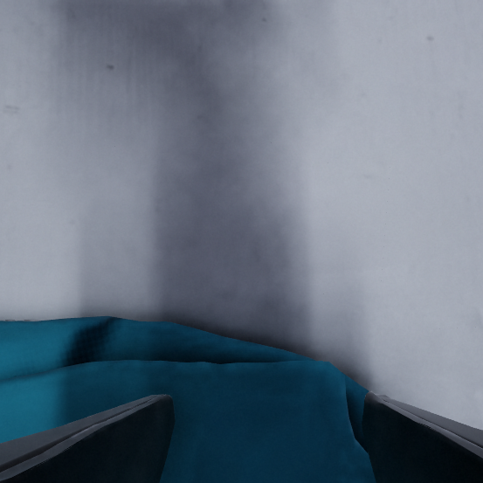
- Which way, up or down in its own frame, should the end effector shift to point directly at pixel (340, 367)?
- Down.
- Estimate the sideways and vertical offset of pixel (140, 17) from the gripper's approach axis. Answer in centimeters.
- Left: 5.7 centimeters, up: 9.0 centimeters.
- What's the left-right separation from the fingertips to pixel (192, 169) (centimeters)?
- Left: 3.2 centimeters.
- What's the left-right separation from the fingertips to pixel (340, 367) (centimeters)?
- Right: 2.7 centimeters.
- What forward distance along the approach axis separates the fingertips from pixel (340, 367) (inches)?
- About 1.3 inches.
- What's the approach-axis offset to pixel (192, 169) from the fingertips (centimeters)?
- About 8.3 centimeters.
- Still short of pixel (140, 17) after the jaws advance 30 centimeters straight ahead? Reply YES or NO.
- NO.
